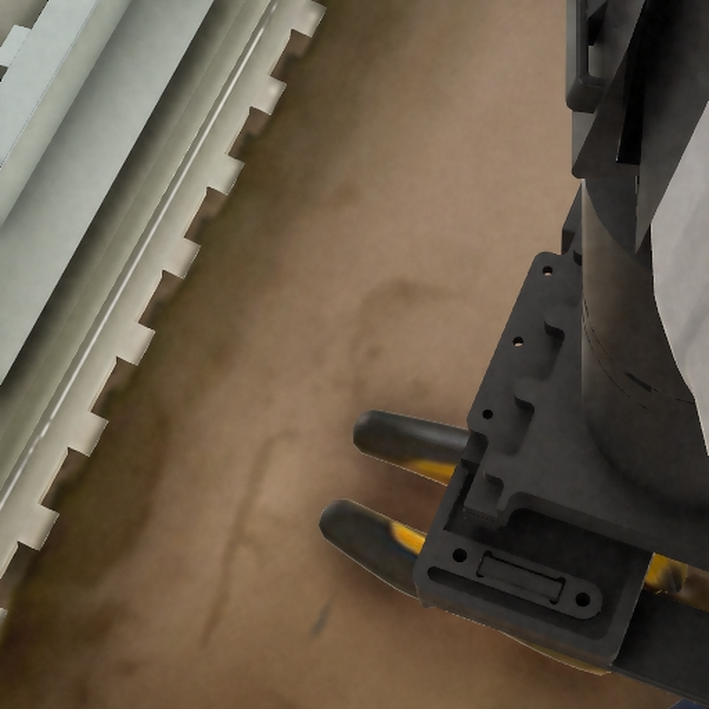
dist point x=643, y=249 to point x=162, y=211 in inches?
Answer:
Between point x=643, y=249 and point x=162, y=211, the distance is 11.7 inches.
What distance is point x=691, y=129 from the camera at in inches?
Answer:
Looking through the camera, point x=691, y=129 is about 10.0 inches away.
I want to know how far point x=39, y=251 is from the camera. [inches]
Answer:
From the viewpoint of this photo, point x=39, y=251 is 21.1 inches away.
distance camera point x=565, y=477
[inches]
Answer:
The z-distance from the camera to point x=565, y=477 is 16.1 inches.
depth from camera for point x=643, y=249
[inches]
Answer:
The camera's distance to point x=643, y=249 comes out to 10.9 inches.
Let me know the depth of point x=162, y=211. [inches]
Answer:
The depth of point x=162, y=211 is 21.8 inches.
